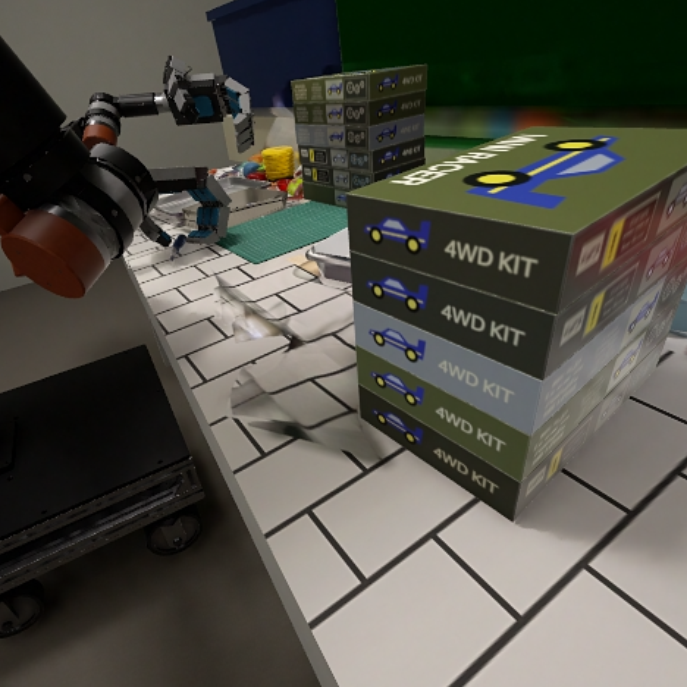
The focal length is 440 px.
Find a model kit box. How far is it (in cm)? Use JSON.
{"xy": [382, 107], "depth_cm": 77.8}
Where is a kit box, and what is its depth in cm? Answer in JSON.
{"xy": [438, 363], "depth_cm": 29.0}
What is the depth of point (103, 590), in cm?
106.7
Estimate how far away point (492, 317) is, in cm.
24.1
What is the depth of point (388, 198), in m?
0.270
